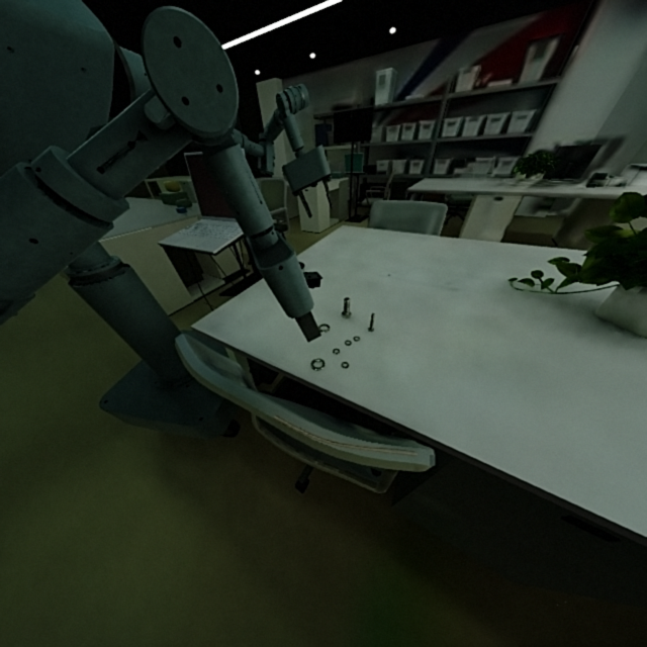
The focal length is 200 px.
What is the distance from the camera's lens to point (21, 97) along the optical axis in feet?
1.10

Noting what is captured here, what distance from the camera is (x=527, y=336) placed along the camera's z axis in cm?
52.6

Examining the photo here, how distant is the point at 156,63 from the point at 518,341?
75.5 cm

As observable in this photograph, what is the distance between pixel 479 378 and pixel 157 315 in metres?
1.05

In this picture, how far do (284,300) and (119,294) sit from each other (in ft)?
2.41

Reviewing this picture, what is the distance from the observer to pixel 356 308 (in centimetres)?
65.1

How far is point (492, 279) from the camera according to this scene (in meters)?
0.75

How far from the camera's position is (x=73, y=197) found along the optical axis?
142 millimetres

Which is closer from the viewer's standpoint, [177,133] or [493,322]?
[177,133]

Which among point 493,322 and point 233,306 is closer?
point 493,322

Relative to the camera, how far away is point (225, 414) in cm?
85.8

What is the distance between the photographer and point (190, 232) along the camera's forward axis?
815mm

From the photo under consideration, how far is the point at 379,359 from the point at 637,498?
40.8cm

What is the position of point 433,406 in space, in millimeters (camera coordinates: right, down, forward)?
(221, 168, 395)

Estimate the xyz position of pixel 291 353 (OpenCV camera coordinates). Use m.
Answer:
(-0.084, 0.079, 0.518)

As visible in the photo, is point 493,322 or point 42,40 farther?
point 493,322

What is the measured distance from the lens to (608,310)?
21.55 inches

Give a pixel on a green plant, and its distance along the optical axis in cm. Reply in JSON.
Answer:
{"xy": [609, 255], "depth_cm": 49.9}
